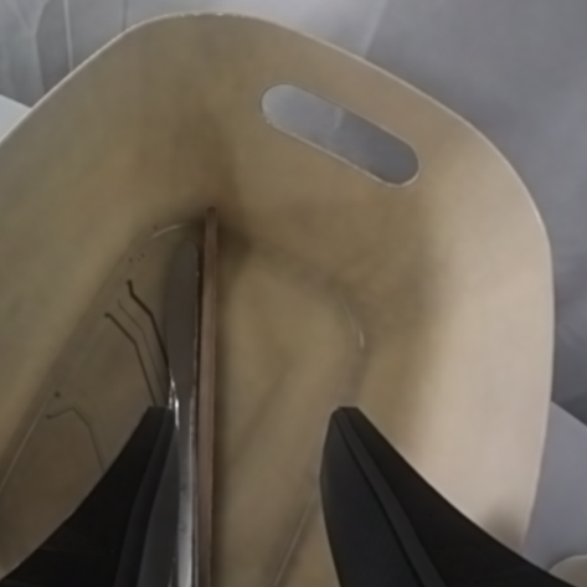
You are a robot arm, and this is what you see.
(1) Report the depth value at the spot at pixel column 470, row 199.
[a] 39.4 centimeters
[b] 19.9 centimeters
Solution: [b] 19.9 centimeters
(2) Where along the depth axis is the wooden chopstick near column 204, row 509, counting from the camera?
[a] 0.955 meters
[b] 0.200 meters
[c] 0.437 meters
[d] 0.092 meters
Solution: [b] 0.200 meters
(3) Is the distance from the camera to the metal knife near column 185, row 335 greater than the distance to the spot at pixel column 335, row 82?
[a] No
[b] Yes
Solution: [b] Yes
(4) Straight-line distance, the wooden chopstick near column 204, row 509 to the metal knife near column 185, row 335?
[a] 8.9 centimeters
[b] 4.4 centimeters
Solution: [a] 8.9 centimeters
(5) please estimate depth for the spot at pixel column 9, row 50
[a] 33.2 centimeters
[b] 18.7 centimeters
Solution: [a] 33.2 centimeters
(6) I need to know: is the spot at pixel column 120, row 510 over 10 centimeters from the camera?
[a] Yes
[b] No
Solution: [b] No
